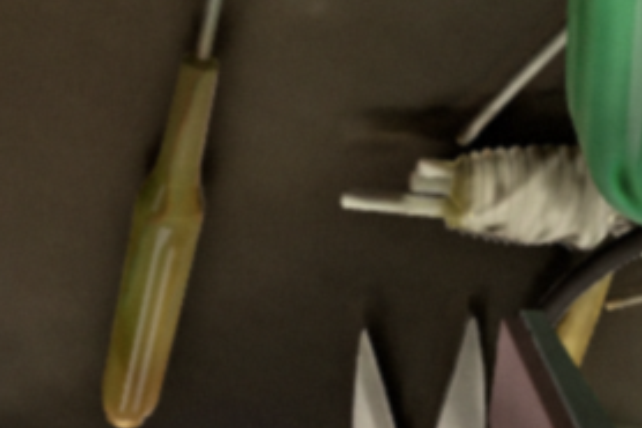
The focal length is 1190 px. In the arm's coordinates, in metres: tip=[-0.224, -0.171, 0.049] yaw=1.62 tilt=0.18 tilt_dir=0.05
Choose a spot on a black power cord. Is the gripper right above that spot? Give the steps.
Black power cord: at (640, 239)
Spot straight below the gripper: (201, 109)
Gap right in the image ≈ 0.100 m
Gap up in the image ≈ -0.030 m
Image right, in the arm's axes = (cos(yaw), sin(yaw)) = (cos(1.62), sin(1.62)) = (-0.049, 0.999)
Image up, in the arm's axes = (-sin(yaw), cos(yaw)) = (-0.999, -0.049)
Move = gap right × image right + gap up × image up = 0.100 × (-0.049, 0.999) + (-0.030) × (-0.999, -0.049) = (0.025, 0.101) m
Target = tip + move = (-0.224, -0.171) + (0.025, 0.101) = (-0.199, -0.070) m
Distance to move = √(0.025² + 0.101²) = 0.104 m
Lined up (within 0.02 m)? 0.104 ≥ 0.02, so no
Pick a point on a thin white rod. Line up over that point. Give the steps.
Thin white rod: at (504, 100)
Spot straight below the gripper: (201, 109)
Gap right in the image ≈ 0.067 m
Gap up in the image ≈ -0.002 m
Image right, in the arm's axes = (cos(yaw), sin(yaw)) = (cos(1.62), sin(1.62)) = (-0.049, 0.999)
Image up, in the arm's axes = (-sin(yaw), cos(yaw)) = (-0.999, -0.049)
Move = gap right × image right + gap up × image up = 0.067 × (-0.049, 0.999) + (-0.002) × (-0.999, -0.049) = (-0.001, 0.067) m
Target = tip + move = (-0.224, -0.171) + (-0.001, 0.067) = (-0.225, -0.104) m
Distance to move = √((-0.001)² + 0.067²) = 0.067 m
Already lined up (within 0.02 m)? 0.067 ≥ 0.02, so no
